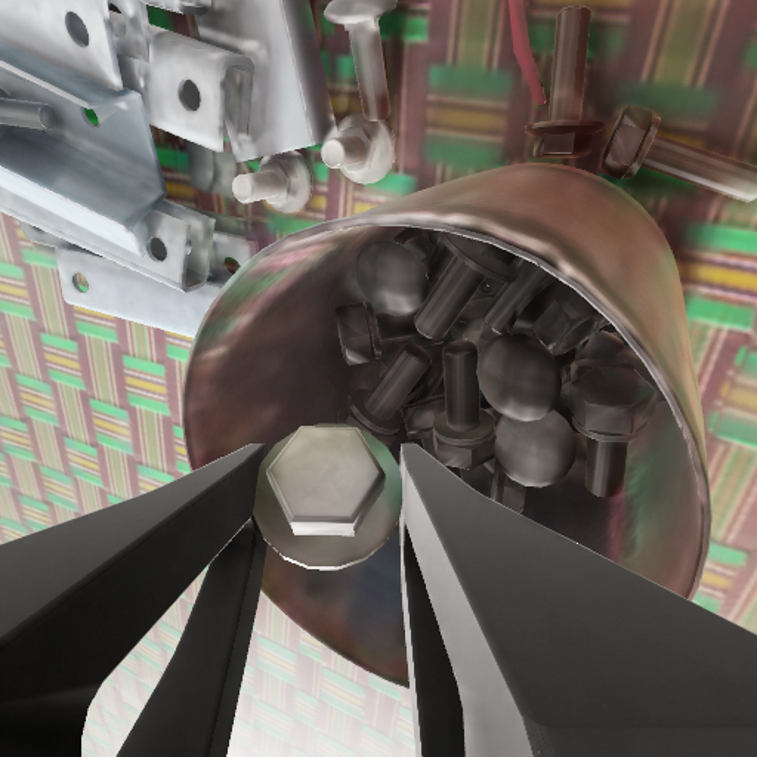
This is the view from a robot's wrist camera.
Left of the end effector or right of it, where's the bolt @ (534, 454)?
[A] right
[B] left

[A] right

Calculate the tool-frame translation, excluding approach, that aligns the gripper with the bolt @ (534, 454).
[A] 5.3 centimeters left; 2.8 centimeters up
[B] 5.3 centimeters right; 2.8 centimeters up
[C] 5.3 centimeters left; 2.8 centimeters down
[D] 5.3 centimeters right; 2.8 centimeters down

[D] 5.3 centimeters right; 2.8 centimeters down

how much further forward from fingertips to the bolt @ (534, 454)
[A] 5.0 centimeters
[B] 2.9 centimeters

[A] 5.0 centimeters

